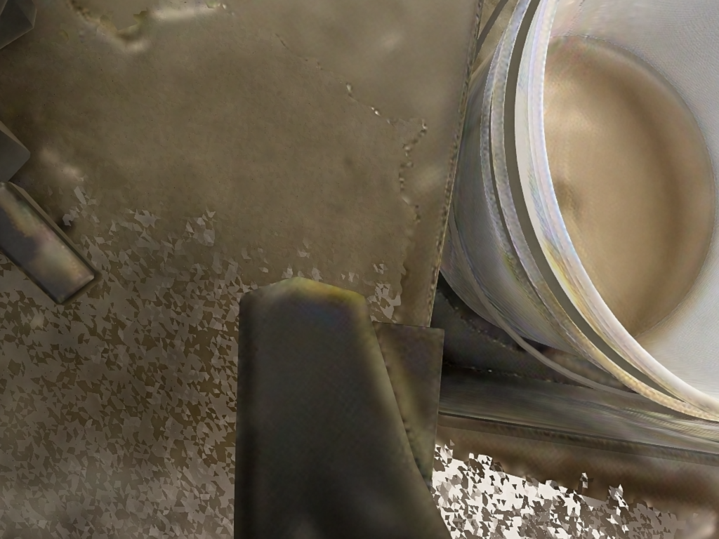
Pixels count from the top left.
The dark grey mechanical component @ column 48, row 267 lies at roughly 139 millimeters from the camera.
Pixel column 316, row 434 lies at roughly 105 millimeters from the camera.
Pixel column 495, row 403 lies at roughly 258 millimeters from the camera.
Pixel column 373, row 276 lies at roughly 196 millimeters from the camera.
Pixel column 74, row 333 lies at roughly 179 millimeters from the camera.
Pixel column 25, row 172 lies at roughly 178 millimeters from the camera.
